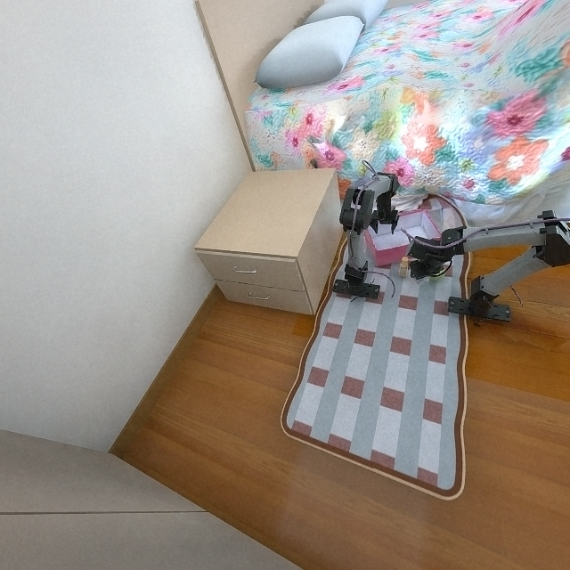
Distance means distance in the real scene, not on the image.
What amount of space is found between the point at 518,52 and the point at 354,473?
143.8cm

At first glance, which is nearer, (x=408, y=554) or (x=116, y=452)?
(x=408, y=554)

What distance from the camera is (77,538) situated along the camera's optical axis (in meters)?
0.38

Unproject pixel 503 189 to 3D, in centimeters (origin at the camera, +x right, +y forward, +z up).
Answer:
(88.2, 112.0, 38.6)

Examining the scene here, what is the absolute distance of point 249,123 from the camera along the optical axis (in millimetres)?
1380

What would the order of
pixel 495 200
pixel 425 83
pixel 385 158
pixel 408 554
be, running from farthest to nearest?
1. pixel 385 158
2. pixel 495 200
3. pixel 425 83
4. pixel 408 554

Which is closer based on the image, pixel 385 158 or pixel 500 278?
pixel 500 278

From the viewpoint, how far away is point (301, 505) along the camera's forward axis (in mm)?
844

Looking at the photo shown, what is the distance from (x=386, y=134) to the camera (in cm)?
127.0

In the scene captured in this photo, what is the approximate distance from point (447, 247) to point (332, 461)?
0.76 m

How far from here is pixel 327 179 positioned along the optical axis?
47.80 inches

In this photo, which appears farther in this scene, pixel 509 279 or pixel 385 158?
pixel 385 158

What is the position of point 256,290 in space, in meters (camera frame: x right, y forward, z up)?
(-0.123, 1.213, -0.025)

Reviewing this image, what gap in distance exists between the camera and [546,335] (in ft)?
3.21

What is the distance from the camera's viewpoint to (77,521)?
430 mm

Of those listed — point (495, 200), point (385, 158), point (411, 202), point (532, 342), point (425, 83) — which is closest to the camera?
point (532, 342)

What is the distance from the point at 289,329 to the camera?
1.24 metres

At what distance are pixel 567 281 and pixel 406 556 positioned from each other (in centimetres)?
112.2

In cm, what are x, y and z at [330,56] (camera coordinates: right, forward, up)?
(18.9, 114.7, 94.4)

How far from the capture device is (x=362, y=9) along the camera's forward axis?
150.5 cm

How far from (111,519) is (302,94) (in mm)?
1542

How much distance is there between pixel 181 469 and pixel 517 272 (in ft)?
4.20

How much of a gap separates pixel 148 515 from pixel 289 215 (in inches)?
38.50
